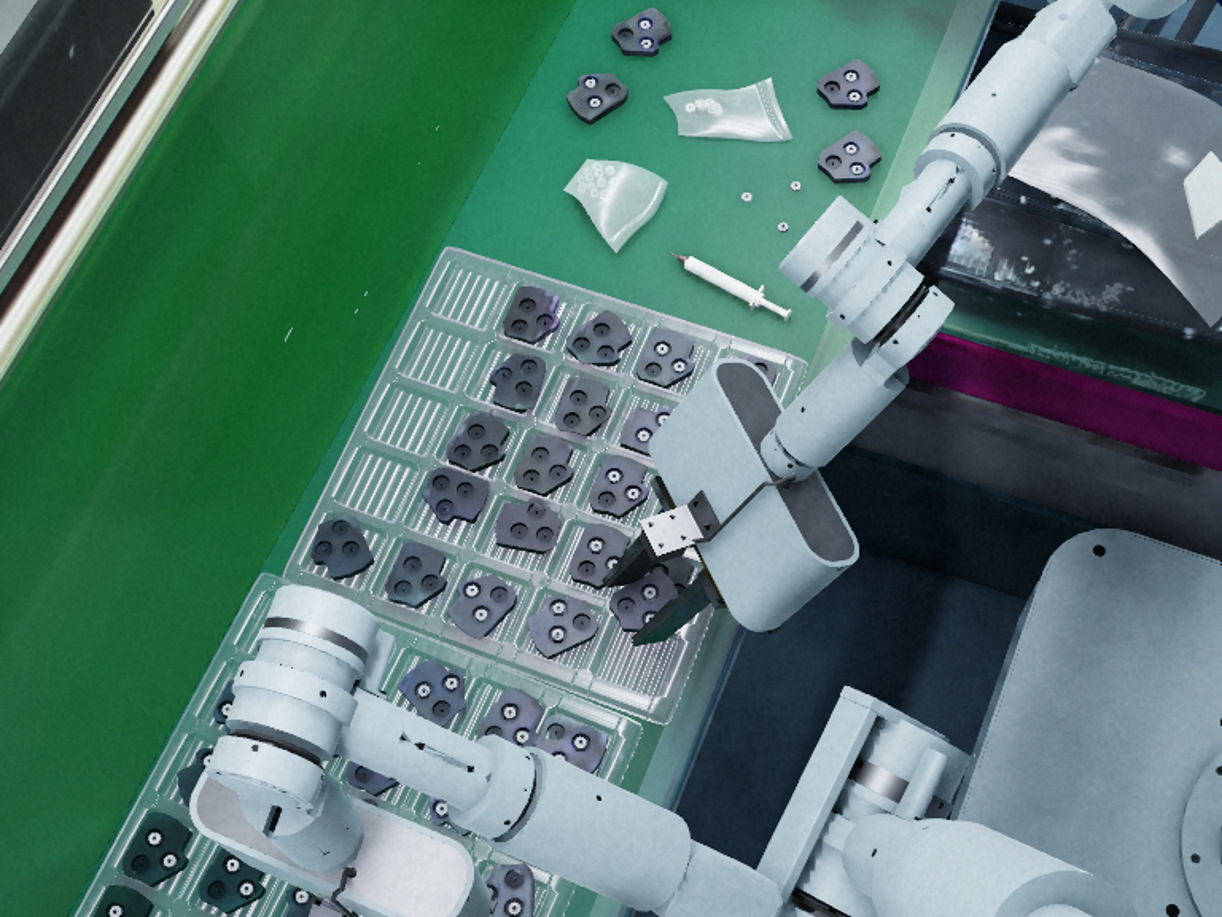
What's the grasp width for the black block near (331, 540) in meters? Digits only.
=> 0.04
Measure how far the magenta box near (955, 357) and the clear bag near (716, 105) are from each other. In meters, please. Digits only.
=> 0.34
